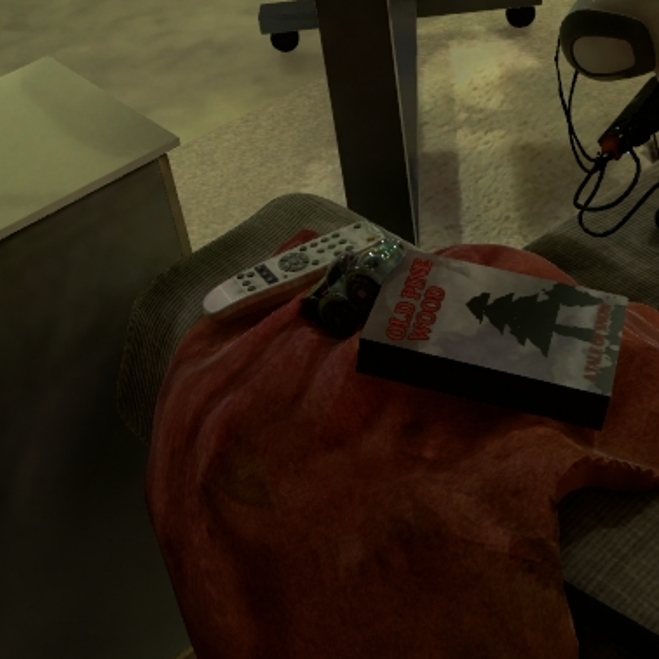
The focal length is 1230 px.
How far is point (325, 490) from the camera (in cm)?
84.2
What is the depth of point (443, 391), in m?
0.844
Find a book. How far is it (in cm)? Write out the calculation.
Position in the image: (490, 316)
Edge pixels: (373, 306), (616, 364)
Apparent size = √((616 − 373)² + (364 − 306)²) = 250 px
Actual size ≈ 17.1 cm
Depth = focal length × actual size / apparent size = 1230 × 17.1 / 250 = 84.1 cm
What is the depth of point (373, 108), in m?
1.636
